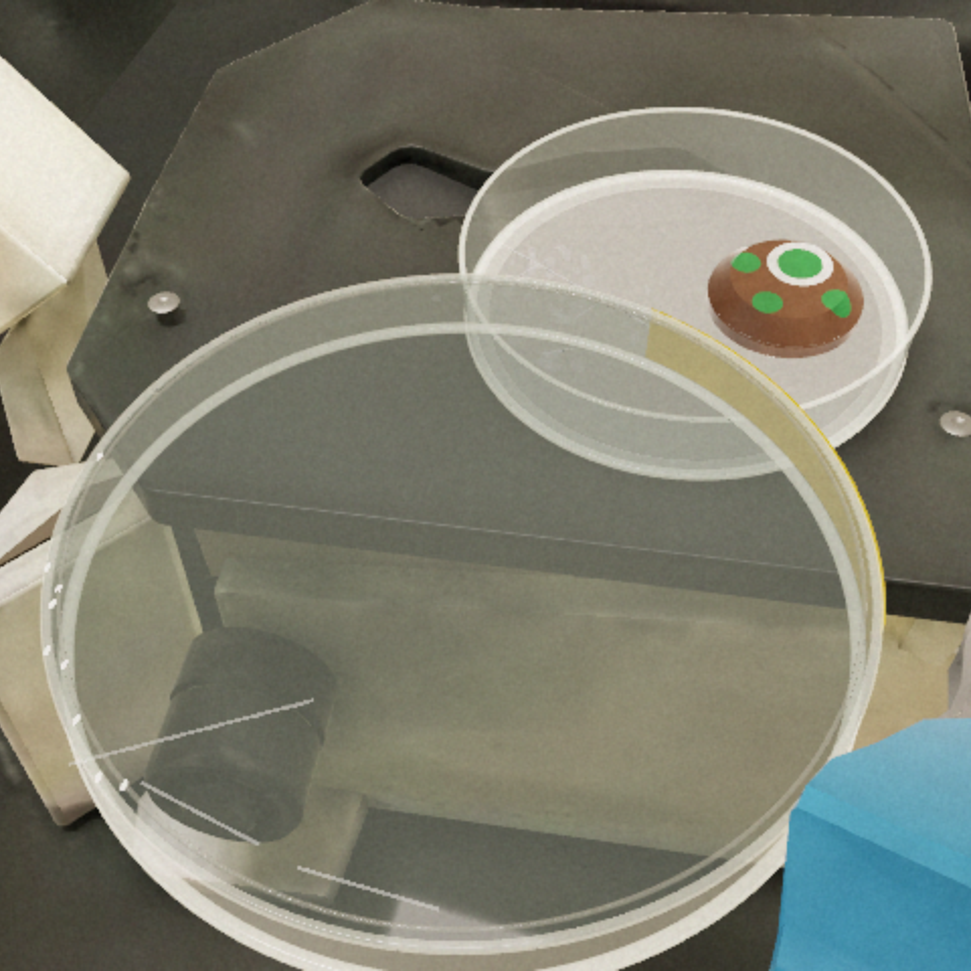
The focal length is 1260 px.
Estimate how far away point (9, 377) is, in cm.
32.5
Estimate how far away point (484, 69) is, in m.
0.34
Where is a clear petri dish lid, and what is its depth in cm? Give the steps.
Location: (397, 747)
Opposite edges: (40, 622), (885, 622)
Apparent size = 885 - 40 = 845 px
Actual size ~ 9.3 cm
Distance from the camera = focal length * actual size / apparent size = 1260 * 9.3 / 845 = 13.9 cm
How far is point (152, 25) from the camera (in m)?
1.14
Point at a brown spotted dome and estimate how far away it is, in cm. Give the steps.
Location: (763, 316)
Opposite edges: (706, 298), (863, 298)
Apparent size = 863 - 706 = 157 px
Actual size ~ 3.1 cm
Distance from the camera = focal length * actual size / apparent size = 1260 * 3.1 / 157 = 24.9 cm
